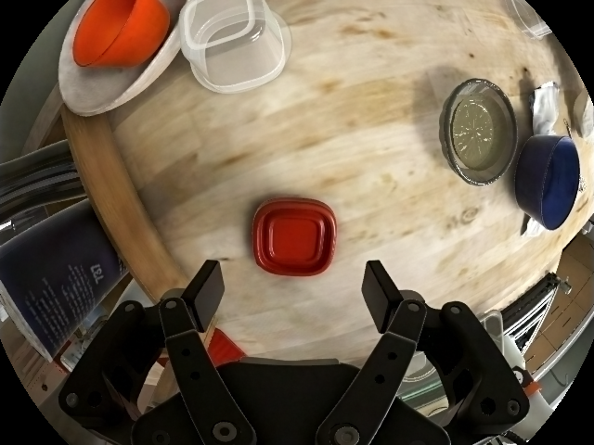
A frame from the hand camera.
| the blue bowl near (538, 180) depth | 116 mm |
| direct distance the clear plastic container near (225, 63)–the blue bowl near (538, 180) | 278 mm |
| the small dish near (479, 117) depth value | 132 mm |
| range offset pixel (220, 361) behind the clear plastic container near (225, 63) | 155 mm |
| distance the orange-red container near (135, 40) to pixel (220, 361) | 355 mm |
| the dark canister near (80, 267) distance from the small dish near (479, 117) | 335 mm |
